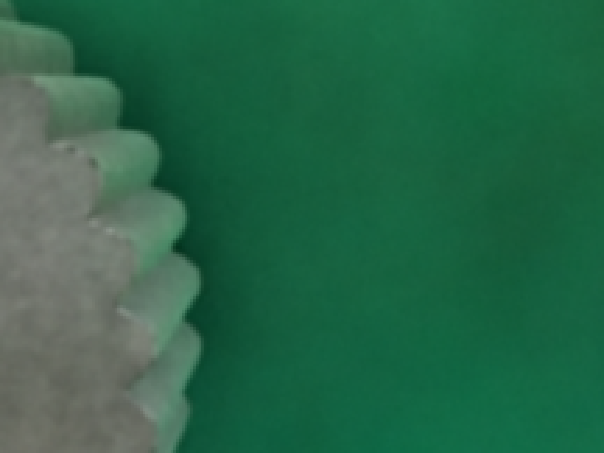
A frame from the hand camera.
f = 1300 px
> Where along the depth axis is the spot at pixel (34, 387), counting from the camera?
149mm
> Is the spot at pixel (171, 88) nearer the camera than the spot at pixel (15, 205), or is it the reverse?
the spot at pixel (15, 205)
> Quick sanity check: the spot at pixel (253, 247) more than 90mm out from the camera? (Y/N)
Y
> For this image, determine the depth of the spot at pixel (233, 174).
206mm
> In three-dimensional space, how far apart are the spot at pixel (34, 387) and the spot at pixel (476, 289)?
83mm
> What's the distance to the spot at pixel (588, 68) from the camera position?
203mm
